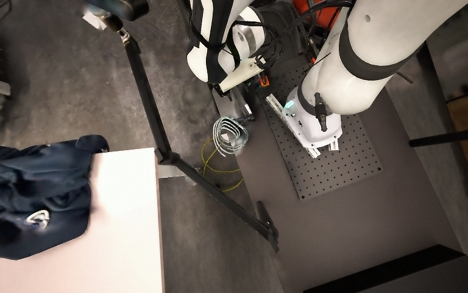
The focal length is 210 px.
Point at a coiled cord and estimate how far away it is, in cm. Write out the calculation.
Location: (237, 137)
Endpoints: (213, 124), (241, 148)
Size in the image = √((241 - 213)² + (148 - 124)²) = 37 px
True size ≈ 13.9 cm
Depth = focal length · true size / size in the image = 210 · 13.9 / 37 = 78.9 cm
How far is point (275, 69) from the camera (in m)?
0.792
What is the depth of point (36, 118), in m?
1.636
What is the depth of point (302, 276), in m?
0.706
